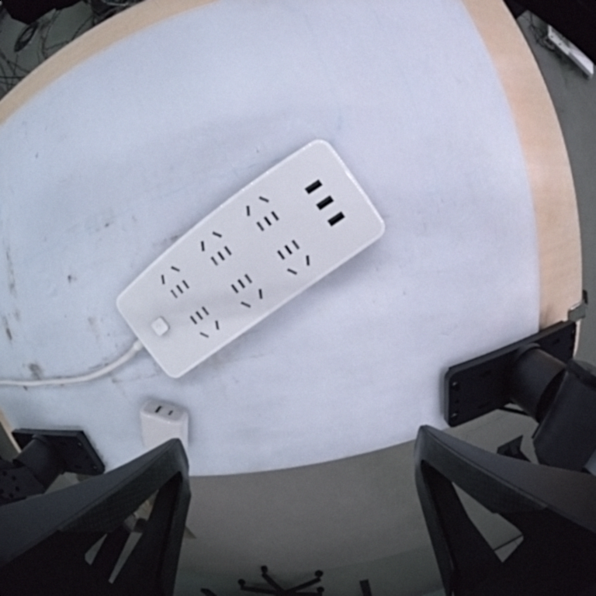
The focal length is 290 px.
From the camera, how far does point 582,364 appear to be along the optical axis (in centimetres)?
15.7

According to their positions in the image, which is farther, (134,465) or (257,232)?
(257,232)

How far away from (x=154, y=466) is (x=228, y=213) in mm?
171

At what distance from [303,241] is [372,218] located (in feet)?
0.17

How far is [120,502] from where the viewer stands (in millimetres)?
46

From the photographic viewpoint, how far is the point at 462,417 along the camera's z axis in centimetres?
25.0

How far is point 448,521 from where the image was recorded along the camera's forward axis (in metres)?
0.06

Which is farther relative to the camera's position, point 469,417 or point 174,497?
point 469,417

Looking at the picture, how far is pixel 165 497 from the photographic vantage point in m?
0.07

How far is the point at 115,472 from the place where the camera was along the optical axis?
5.4 cm

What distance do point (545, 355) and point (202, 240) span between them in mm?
331

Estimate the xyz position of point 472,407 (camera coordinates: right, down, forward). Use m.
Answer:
(0.180, 0.113, 0.248)

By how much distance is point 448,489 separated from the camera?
0.07 metres

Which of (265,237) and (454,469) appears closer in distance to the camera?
(454,469)

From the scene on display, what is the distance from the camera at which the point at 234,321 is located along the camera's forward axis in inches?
8.43

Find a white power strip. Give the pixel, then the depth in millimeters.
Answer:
(272, 233), 201 millimeters

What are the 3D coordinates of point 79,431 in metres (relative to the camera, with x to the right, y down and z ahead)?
(-0.281, 0.172, 0.271)
